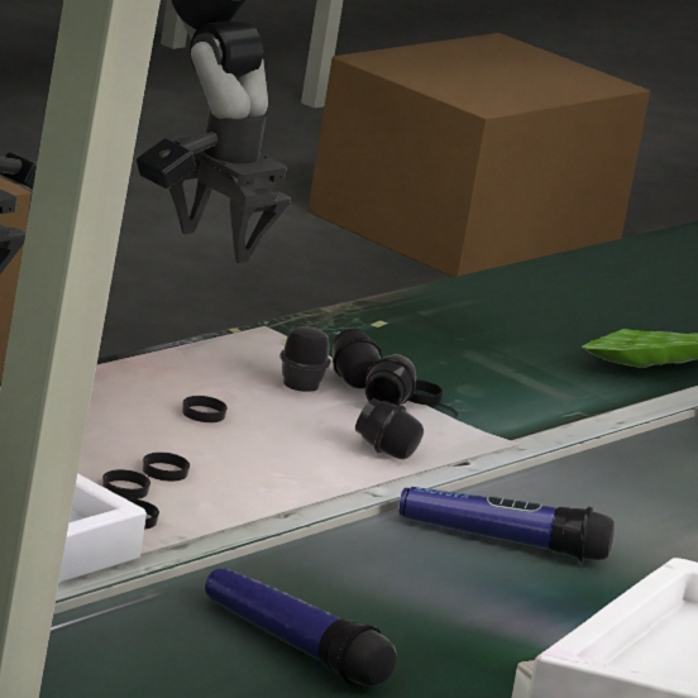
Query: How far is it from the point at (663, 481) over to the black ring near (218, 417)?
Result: A straight line from the point at (663, 481) to the black ring near (218, 417) would be 0.45 meters long.
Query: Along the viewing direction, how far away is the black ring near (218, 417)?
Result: By my estimate, the black ring near (218, 417) is 2.93 meters from the camera.
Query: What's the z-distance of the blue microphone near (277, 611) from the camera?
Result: Seen from the camera, the blue microphone near (277, 611) lies at a depth of 2.52 meters.
